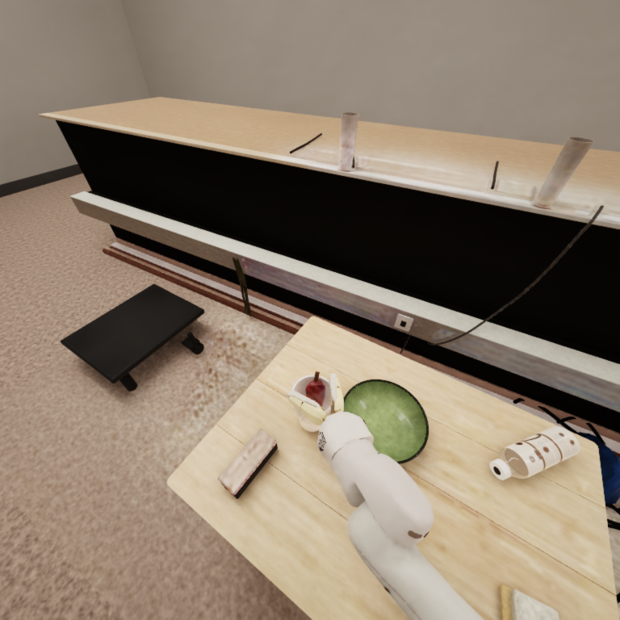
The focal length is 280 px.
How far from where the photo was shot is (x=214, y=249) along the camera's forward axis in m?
1.376

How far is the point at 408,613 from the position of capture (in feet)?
1.124

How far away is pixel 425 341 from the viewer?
4.159 ft

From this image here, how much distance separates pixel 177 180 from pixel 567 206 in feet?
5.074

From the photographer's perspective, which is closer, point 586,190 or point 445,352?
point 586,190

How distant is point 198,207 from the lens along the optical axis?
1.447 meters

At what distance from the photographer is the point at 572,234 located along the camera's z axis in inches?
30.58

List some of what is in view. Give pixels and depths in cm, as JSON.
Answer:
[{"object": "white plastic bottle", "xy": [545, 454], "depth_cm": 59.7}]

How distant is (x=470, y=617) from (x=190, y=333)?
127.9 cm

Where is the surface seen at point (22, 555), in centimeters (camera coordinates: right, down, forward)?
(-87.7, 74.9, 85.0)

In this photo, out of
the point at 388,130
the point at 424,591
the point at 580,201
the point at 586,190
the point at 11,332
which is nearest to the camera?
the point at 424,591

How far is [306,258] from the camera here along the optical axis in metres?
1.305

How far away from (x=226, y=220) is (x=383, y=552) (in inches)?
54.91

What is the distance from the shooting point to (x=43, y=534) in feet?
2.915

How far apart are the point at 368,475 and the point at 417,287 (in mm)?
857

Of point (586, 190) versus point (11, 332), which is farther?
point (11, 332)

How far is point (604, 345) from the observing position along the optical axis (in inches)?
35.98

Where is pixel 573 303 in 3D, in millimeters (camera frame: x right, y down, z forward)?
(832, -19, 882)
